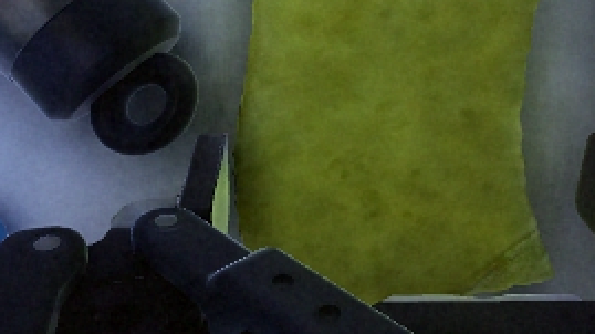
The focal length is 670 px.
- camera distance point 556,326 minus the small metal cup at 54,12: -0.044 m
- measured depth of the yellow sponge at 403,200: 0.160 m
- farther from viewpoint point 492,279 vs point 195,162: point 492,279
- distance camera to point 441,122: 0.158 m
